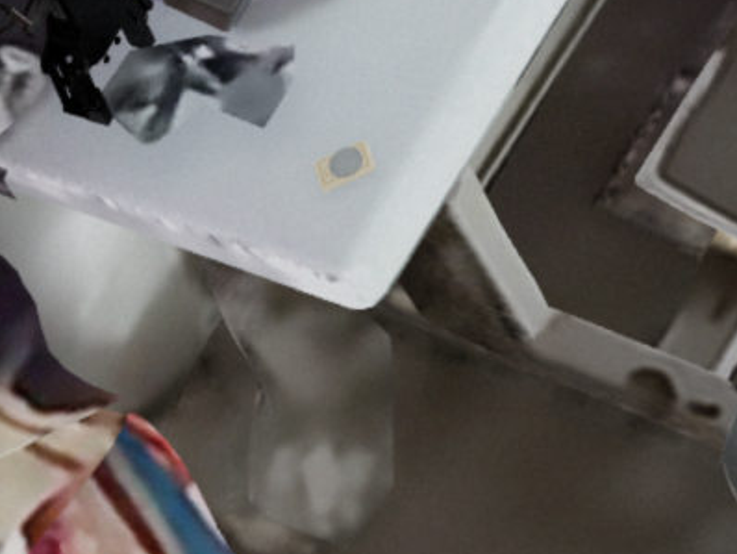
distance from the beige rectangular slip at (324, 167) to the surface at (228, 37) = 0.4 ft
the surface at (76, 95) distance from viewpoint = 5.2 ft
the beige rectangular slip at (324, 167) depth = 5.2 ft
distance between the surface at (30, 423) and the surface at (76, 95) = 0.9 ft
